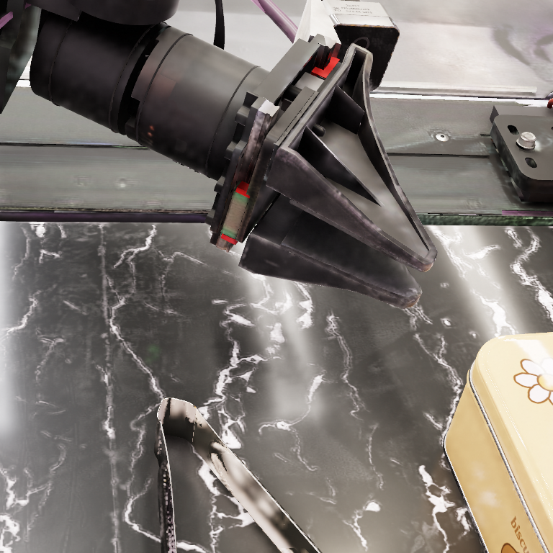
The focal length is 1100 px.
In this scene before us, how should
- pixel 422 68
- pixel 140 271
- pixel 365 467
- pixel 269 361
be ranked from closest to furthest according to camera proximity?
pixel 365 467
pixel 269 361
pixel 140 271
pixel 422 68

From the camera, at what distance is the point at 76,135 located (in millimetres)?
655

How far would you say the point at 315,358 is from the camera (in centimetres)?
55.2

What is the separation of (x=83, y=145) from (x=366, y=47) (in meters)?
0.186

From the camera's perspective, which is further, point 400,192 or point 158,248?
point 158,248

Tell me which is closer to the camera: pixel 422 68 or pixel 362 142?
pixel 362 142

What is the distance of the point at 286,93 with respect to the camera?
50.1cm

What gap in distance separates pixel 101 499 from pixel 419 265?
0.168 m

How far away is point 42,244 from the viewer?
0.587 meters

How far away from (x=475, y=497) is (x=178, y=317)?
0.174m

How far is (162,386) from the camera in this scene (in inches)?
20.61

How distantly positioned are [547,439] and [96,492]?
191mm

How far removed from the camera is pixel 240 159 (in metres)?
0.470

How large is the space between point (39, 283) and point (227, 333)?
0.329ft

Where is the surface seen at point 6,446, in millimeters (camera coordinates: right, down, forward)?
(-119, 75, 485)

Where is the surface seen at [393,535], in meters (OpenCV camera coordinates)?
(0.051, 0.112, 0.478)

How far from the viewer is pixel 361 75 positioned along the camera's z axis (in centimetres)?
51.6

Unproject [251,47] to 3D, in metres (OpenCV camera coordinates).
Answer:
(-0.017, -0.159, 0.763)

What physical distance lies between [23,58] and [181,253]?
136mm

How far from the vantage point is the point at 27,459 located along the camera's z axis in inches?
18.94

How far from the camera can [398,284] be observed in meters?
0.483

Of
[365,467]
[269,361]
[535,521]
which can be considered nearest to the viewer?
[535,521]
